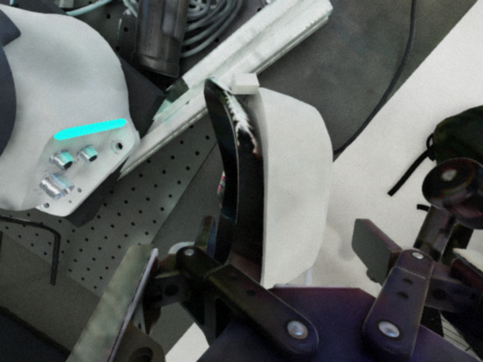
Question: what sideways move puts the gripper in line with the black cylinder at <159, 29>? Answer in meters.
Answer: 0.110 meters left

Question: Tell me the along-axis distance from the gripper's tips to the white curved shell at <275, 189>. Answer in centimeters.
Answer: ~0.7 centimeters

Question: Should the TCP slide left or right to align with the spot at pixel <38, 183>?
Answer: left

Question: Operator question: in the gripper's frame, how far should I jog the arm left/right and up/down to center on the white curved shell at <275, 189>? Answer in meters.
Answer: 0.003 meters left / 0.020 meters up

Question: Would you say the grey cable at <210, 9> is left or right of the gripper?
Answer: left

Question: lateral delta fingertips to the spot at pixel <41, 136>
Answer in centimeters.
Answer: 17.6 centimeters left

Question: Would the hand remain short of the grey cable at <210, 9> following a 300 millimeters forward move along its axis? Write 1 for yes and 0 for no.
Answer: 0

